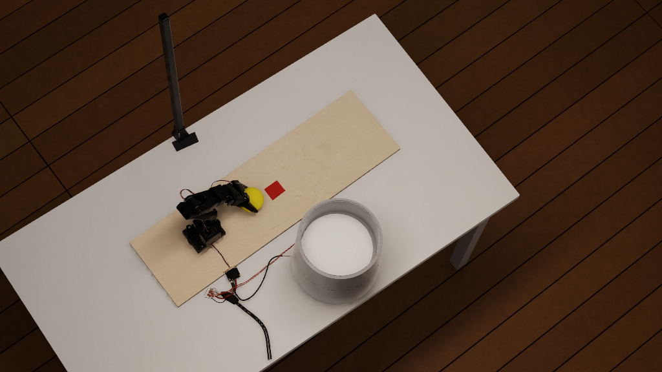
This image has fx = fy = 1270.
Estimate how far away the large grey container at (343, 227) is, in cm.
382.2
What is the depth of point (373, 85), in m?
3.947
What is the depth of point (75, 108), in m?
4.645
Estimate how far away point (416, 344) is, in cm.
439.5
